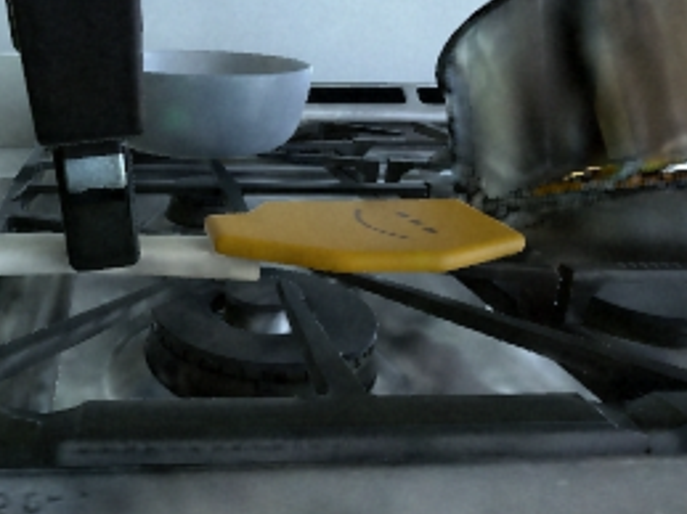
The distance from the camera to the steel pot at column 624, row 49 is 28.7cm.
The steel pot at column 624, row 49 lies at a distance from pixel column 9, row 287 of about 30.7cm.
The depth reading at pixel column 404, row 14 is 78.0cm.
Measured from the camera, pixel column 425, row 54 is 80.4cm away.
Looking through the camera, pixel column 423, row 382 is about 37.3cm away.
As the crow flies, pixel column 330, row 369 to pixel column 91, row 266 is 8.7cm.
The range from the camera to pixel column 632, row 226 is 31.5cm.
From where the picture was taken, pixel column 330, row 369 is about 22.6cm away.
